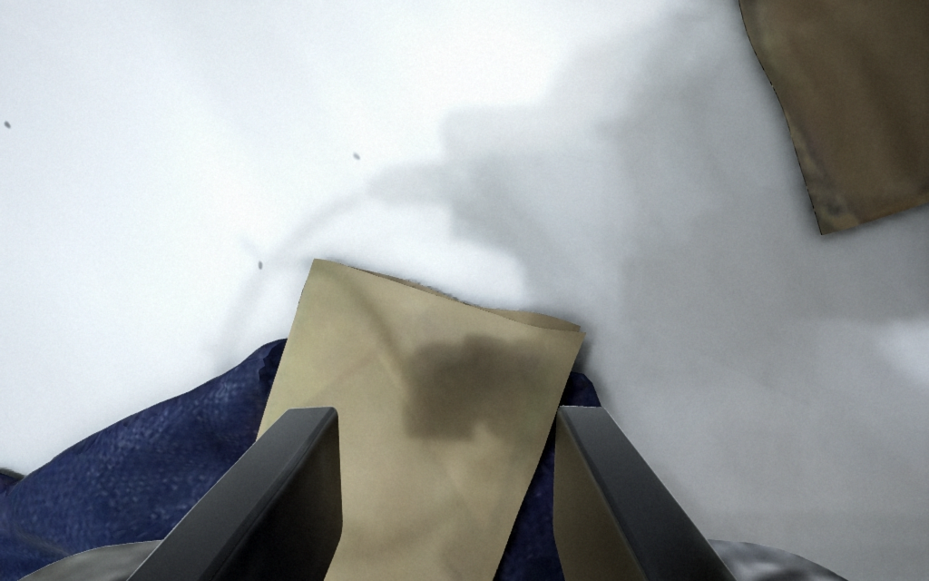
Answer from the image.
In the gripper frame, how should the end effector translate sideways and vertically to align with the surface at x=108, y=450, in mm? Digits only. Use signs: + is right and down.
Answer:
[-151, 59]
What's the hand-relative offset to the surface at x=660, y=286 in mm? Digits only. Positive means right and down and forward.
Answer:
[71, -16, 90]
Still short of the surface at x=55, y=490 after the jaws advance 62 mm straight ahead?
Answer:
Yes
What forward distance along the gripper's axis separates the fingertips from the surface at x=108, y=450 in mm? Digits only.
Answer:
116
